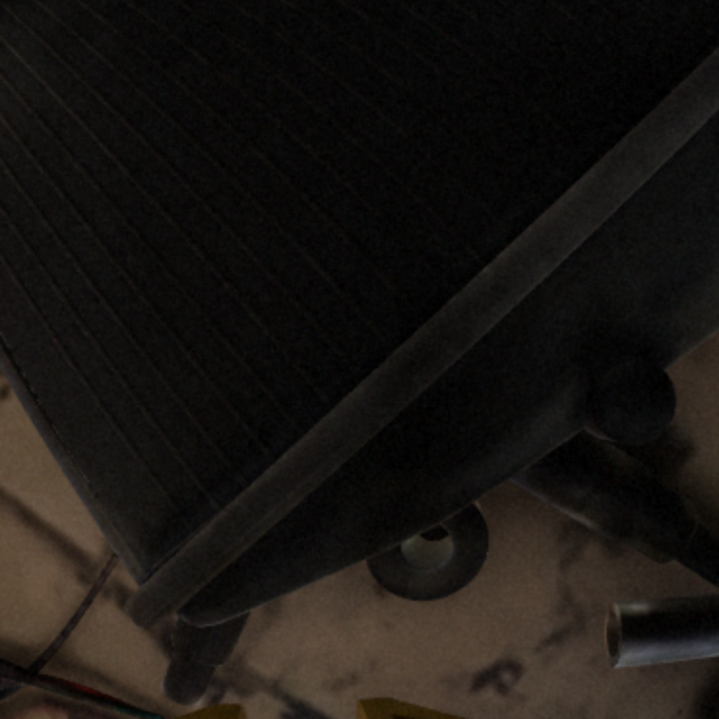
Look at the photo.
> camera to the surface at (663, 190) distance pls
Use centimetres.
About 8.1 centimetres
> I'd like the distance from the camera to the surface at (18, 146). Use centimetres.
About 11.1 centimetres
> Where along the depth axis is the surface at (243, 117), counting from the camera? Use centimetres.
About 10.0 centimetres
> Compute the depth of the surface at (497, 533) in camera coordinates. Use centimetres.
About 12.0 centimetres
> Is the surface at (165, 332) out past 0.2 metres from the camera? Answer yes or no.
No
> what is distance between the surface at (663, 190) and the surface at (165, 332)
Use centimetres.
About 8.5 centimetres
